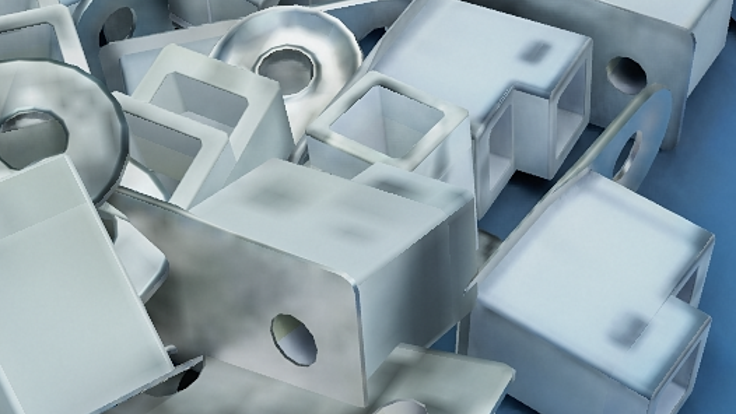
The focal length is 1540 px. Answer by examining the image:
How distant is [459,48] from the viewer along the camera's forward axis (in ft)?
0.636

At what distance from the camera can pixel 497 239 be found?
19.3 cm

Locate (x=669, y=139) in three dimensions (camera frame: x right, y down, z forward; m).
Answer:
(0.040, -0.009, 0.201)

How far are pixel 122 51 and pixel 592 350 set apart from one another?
75 mm

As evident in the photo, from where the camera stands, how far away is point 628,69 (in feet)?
0.672

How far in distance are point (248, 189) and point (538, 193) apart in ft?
0.168

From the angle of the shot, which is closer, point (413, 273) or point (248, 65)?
point (413, 273)

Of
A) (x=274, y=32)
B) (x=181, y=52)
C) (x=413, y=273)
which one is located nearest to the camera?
(x=413, y=273)

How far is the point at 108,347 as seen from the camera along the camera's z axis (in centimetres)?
14.2

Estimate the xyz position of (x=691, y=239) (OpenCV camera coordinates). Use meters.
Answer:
(0.036, 0.004, 0.170)

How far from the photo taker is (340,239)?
153 mm

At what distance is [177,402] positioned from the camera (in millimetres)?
157

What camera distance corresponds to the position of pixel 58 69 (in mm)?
163

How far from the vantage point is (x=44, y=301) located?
0.461 feet

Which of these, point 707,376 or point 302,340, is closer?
point 302,340

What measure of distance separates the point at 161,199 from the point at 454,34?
2.06 inches

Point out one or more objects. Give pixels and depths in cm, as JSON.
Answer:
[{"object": "loose white housing", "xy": [628, 320], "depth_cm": 16.3}]

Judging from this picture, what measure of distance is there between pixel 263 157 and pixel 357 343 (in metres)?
0.036
